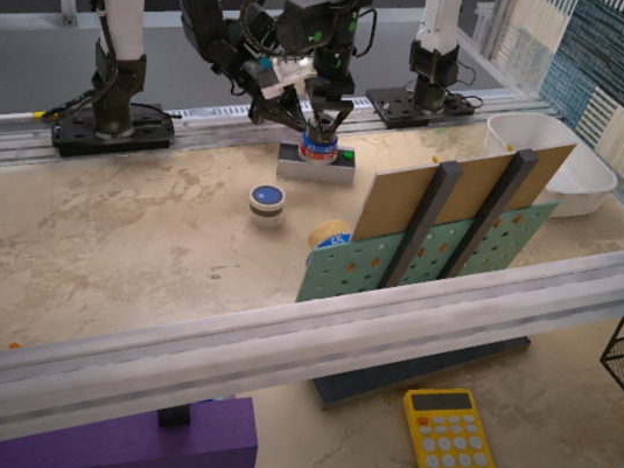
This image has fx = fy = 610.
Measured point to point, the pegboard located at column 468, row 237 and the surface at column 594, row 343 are 29.1cm apart.
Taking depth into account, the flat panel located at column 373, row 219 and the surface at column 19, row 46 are 101.2cm apart.
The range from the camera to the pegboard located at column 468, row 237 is 70.0cm.
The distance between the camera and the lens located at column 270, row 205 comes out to 90.5cm.
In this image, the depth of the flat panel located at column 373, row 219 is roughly 61.1cm.
